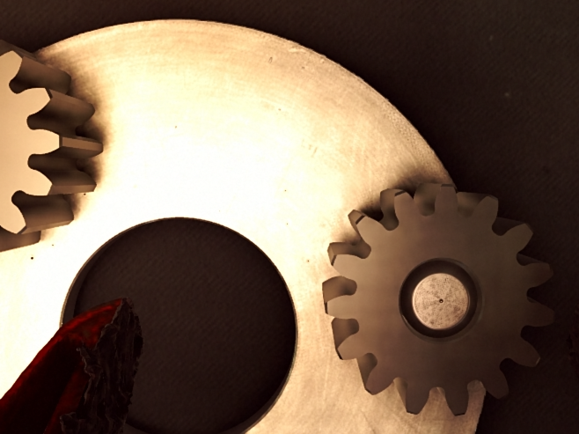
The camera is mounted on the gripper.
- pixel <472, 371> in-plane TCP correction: 0.8 inches right, 0.8 inches down
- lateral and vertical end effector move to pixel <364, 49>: 0.2 inches right, 0.9 inches up
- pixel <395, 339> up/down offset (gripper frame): 0.6 inches down
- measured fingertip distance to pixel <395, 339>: 0.9 inches
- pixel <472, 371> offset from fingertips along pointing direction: 0.6 inches
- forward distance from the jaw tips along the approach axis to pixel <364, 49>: 2.9 inches
